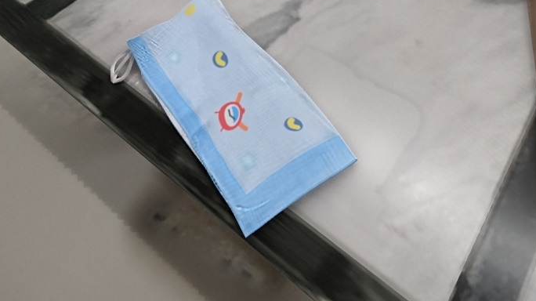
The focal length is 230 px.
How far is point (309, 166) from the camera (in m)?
0.211
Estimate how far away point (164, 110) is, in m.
0.246
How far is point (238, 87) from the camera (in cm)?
24.3
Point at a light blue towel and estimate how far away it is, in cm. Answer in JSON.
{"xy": [259, 138], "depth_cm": 22.4}
